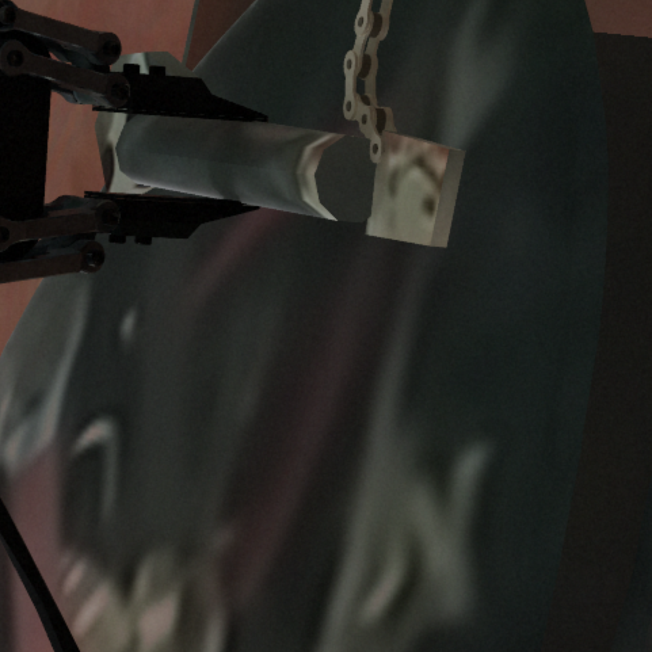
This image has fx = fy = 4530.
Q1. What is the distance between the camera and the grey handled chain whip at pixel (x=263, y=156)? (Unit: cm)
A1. 137

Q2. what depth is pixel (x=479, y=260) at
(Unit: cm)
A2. 140

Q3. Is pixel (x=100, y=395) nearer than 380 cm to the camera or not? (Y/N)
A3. Y

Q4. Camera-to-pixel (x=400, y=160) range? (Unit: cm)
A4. 132

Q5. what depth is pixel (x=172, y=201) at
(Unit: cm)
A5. 138

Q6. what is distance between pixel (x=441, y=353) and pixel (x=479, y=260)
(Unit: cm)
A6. 3

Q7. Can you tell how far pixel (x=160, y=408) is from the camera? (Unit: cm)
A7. 161

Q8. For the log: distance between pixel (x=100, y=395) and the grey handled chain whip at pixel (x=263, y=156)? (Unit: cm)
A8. 31

